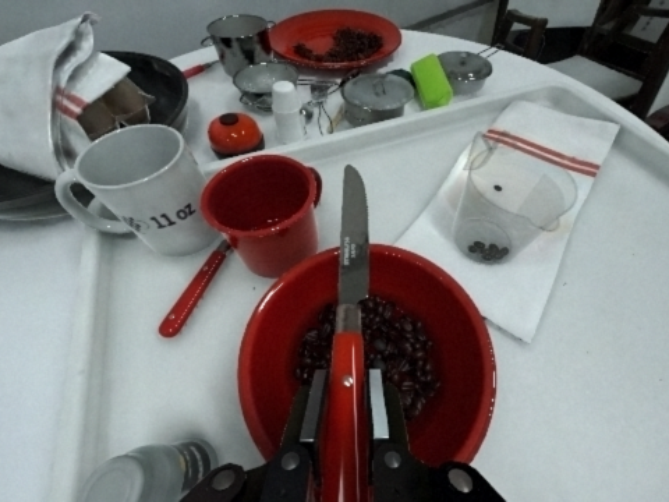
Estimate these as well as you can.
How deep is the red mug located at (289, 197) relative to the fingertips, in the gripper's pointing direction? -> 0.185 m
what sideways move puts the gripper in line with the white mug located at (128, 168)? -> left 0.210 m
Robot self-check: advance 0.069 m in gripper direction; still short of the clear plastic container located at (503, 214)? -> yes
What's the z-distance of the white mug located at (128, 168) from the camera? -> 0.267 m
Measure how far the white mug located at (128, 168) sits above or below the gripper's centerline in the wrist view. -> up 0.091 m
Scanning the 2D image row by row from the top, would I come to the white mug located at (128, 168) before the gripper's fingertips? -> yes
